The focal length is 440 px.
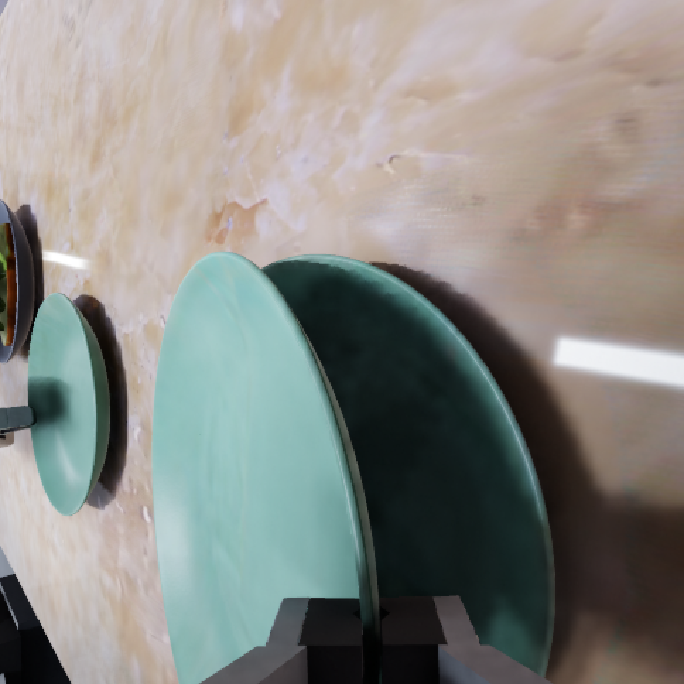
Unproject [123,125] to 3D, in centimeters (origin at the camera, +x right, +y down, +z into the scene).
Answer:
(-14.7, -14.4, 31.2)

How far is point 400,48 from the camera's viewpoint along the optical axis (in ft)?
0.503

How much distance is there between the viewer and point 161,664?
0.904 feet

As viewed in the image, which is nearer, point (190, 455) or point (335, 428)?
point (335, 428)

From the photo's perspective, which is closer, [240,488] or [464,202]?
[464,202]

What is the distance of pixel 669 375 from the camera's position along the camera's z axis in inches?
3.88

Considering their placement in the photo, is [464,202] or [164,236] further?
[164,236]

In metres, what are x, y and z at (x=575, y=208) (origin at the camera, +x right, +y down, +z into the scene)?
(0.059, -0.033, 0.114)

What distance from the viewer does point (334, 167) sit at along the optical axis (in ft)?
0.569

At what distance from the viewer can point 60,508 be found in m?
0.353

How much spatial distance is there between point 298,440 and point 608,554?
0.085 meters

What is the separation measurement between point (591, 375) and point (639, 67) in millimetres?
71

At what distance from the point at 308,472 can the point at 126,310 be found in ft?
0.796

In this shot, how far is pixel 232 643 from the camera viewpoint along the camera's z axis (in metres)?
0.166

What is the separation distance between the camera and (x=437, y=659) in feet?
0.198

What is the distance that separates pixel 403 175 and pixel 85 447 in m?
0.345

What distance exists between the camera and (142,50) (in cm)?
29.1
